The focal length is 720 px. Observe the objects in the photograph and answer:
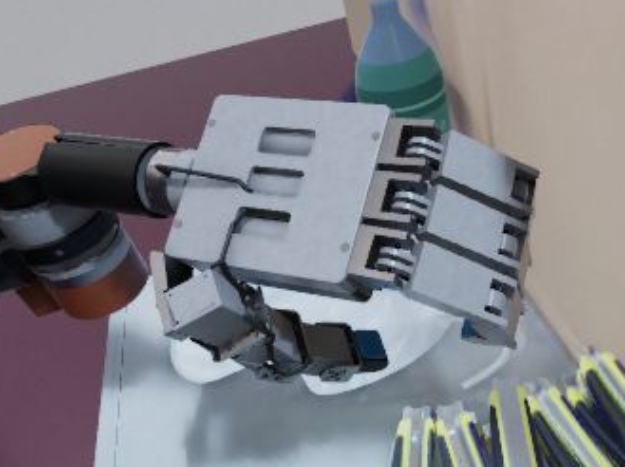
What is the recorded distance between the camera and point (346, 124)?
1.284 ft

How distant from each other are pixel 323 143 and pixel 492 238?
10.4cm

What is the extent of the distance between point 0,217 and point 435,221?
305 mm

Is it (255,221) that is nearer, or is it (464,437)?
(255,221)

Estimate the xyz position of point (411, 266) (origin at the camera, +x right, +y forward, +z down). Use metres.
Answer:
(0.050, 0.362, 0.017)

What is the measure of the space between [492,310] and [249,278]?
0.447 ft

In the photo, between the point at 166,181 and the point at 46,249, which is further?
the point at 46,249

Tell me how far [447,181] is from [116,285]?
0.289 m

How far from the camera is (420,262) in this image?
1.171 ft

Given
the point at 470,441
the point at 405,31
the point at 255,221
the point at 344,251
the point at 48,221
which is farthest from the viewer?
the point at 405,31

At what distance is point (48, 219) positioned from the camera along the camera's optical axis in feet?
1.672

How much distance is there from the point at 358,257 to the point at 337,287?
0.79 inches

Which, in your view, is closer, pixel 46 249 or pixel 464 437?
pixel 464 437

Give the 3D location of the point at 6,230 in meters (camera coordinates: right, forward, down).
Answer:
(-0.202, 0.521, -0.001)

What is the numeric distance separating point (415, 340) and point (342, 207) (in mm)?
280

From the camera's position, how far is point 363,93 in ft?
2.408

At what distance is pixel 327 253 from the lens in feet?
1.208

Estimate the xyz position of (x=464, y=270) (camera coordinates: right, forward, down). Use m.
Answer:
(0.078, 0.365, 0.019)

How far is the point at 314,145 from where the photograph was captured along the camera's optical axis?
39.6 cm

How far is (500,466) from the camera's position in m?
0.426

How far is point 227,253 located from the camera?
0.396m

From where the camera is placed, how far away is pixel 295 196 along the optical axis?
397 millimetres

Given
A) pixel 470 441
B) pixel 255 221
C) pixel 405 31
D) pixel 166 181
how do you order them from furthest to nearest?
pixel 405 31 > pixel 470 441 > pixel 166 181 > pixel 255 221
